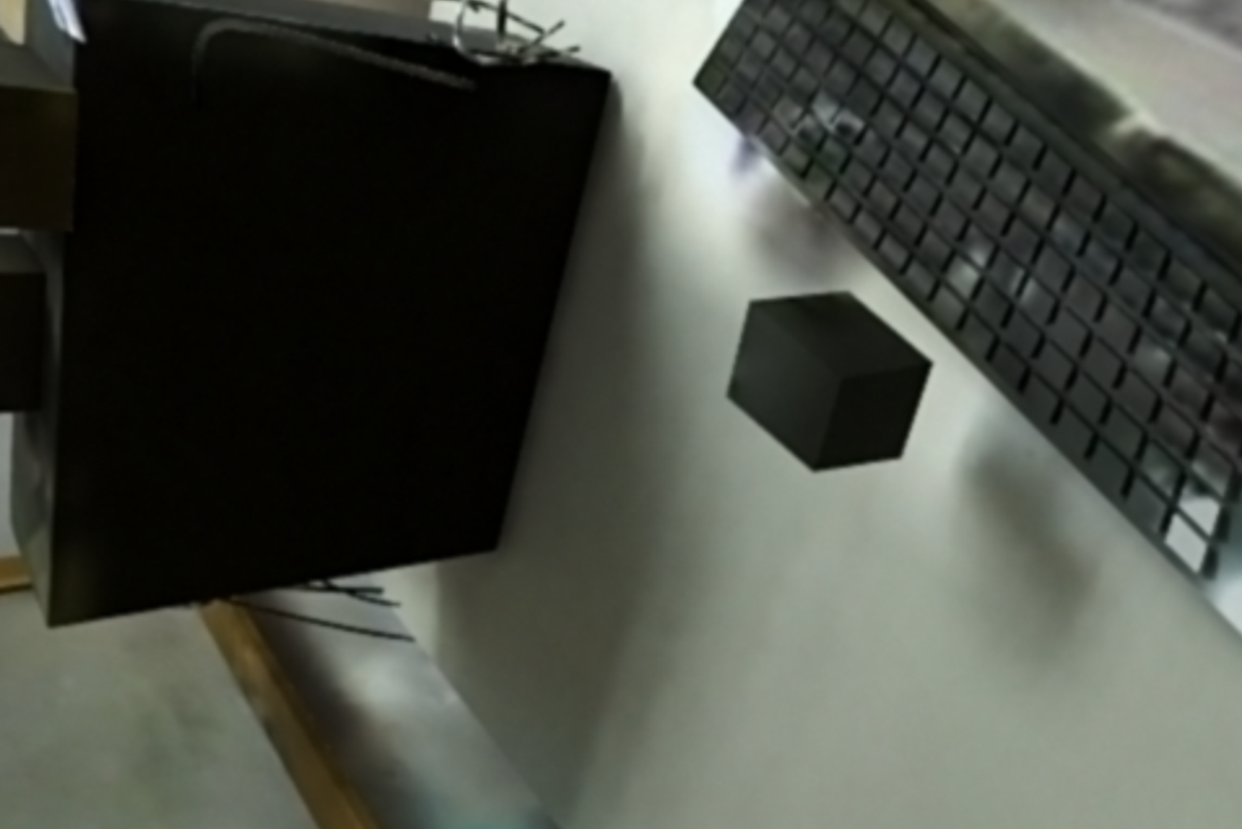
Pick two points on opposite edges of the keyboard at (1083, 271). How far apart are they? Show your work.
Actual size ≈ 12.3 cm
Edge pixels: (982, 374), (1158, 197)
Size in pixels = √((1158 - 982)² + (374 - 197)²) = 250 px
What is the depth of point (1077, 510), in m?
0.57
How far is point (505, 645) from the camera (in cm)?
102.7
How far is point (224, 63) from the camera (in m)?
0.68
